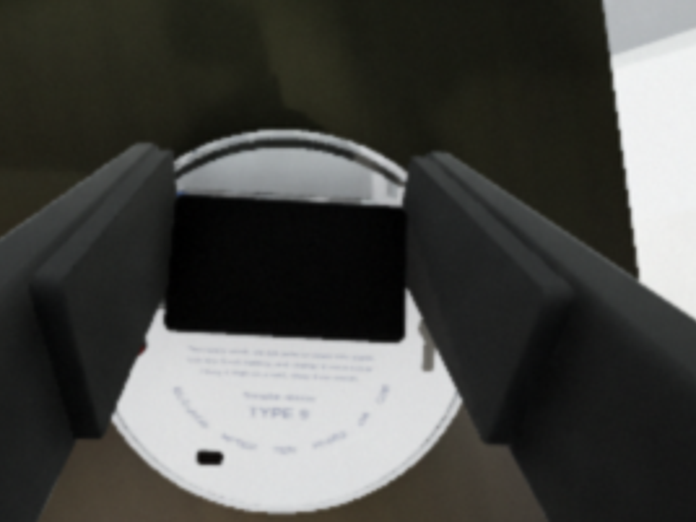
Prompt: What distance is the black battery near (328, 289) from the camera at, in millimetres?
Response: 72

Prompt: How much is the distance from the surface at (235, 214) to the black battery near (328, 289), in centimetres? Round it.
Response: 2

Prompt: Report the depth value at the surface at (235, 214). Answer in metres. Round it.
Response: 0.07

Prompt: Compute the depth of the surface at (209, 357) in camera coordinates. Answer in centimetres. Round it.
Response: 10

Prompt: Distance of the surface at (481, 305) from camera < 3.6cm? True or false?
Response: false

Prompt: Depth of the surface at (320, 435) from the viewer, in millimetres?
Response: 107

